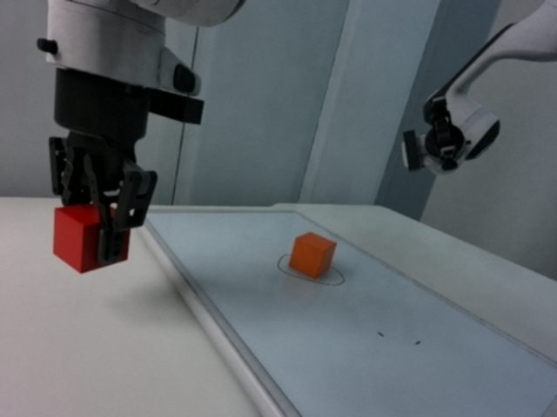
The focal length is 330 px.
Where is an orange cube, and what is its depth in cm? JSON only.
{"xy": [320, 254], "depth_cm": 48.0}
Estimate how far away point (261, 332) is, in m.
0.349
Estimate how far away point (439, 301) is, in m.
0.519
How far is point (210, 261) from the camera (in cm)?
47.4
